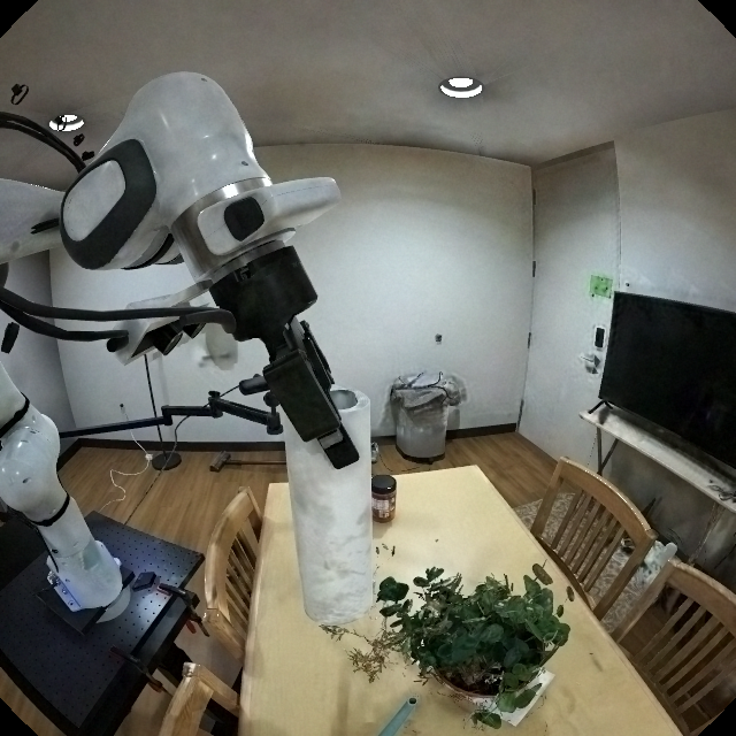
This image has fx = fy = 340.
The green plant at x=501, y=629: less than 86 centimetres from camera? (yes/no)
Yes.
How long would a straight line from the dining chair at x=638, y=538 to the green plant at x=501, y=629 be? Reply in plain English.
54.5 centimetres or so.
What's the distance to the dining chair at x=638, y=538 from the camera position? Reply in plain English.
Around 61.2 centimetres.
Am I right that the spot at x=196, y=154 is closer to the camera than the spot at x=53, y=551, or not? (yes/no)
Yes.
The spot at x=269, y=680 or the spot at x=543, y=553: which one is nearer the camera? Reply in plain English.
Pretty sure it's the spot at x=269, y=680.
Checking: how far is the spot at x=269, y=680 from the spot at x=668, y=311? Reply in plain English.
Somewhere around 197.1 centimetres.
Could you tell me how far apart the spot at x=53, y=551 and the spot at x=543, y=553 really are? Reply in plain English.
Around 111.1 centimetres, point to point.
Find the depth of the spot at x=436, y=636. Reply in plain English.
44.1 centimetres, roughly.
